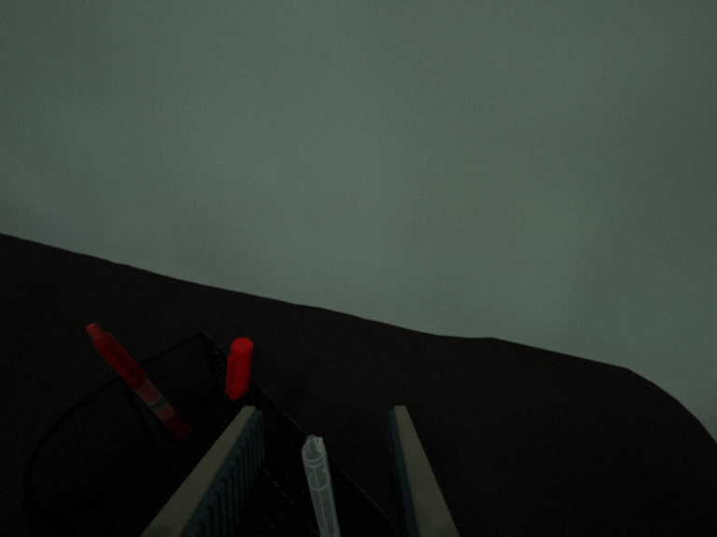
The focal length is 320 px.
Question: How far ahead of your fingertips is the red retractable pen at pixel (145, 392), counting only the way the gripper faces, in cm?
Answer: Something like 9.9 cm.

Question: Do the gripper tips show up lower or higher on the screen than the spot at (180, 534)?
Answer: The gripper tips are higher in the shot.

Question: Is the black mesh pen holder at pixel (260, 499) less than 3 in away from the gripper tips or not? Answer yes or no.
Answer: No

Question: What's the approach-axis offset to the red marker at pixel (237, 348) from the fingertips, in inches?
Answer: 2.8 in or so.

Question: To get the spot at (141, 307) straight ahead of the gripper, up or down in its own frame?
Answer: In the gripper's own frame, pointing straight at the spot at (141, 307) requires the gripper to move down.

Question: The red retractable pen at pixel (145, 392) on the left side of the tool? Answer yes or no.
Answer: Yes

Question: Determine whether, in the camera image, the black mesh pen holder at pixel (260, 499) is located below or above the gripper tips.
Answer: The black mesh pen holder at pixel (260, 499) appears below the gripper tips in the camera image.

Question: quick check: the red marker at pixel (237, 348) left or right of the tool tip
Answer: Left!

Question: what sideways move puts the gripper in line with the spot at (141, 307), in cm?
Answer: 27.2 cm to the left or so.

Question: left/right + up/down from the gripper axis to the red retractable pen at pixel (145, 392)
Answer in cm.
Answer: It's 13.6 cm to the left and 3.7 cm down.

